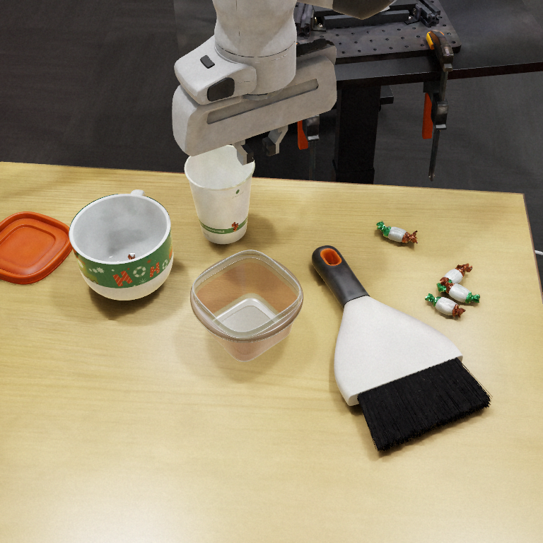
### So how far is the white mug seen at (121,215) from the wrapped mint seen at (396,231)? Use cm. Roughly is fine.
36

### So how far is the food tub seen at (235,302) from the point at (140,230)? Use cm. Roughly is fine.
16

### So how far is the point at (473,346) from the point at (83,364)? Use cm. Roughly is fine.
46

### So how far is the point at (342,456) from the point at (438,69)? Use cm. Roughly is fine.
66

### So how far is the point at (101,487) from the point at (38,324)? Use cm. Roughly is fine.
24

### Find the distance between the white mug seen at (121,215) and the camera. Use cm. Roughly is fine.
97

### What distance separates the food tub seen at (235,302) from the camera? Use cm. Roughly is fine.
94

